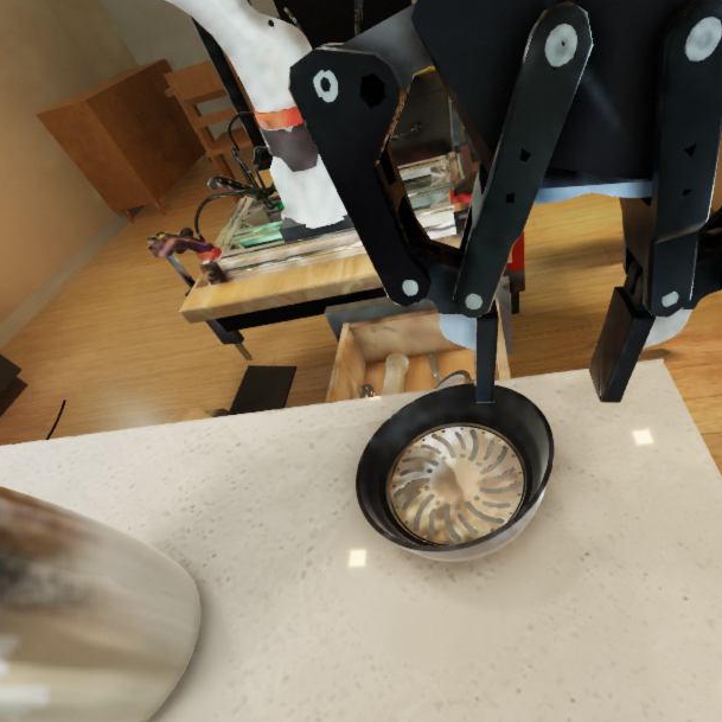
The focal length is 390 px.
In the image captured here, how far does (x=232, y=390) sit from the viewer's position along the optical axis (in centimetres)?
187.6

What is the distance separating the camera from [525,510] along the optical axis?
0.125 m

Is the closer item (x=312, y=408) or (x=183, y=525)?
(x=183, y=525)

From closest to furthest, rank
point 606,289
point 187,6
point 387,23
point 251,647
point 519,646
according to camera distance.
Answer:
point 387,23 < point 519,646 < point 251,647 < point 187,6 < point 606,289

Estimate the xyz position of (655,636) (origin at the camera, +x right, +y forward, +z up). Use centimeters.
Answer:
(10.5, 10.8, -10.1)

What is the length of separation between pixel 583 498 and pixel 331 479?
0.421 feet

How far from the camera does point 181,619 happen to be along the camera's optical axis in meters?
0.162

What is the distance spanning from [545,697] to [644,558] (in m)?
0.065

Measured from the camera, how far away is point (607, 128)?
0.297ft

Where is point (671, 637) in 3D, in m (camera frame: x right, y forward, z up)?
(0.110, 0.106, -0.100)

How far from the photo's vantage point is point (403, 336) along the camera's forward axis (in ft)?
2.310

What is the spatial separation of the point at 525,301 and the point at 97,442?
167.4 cm

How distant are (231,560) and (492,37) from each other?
217mm

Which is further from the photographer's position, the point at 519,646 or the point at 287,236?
the point at 287,236

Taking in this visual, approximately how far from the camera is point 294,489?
0.214m

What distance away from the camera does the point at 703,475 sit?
0.465 ft

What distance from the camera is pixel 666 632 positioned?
10.8cm

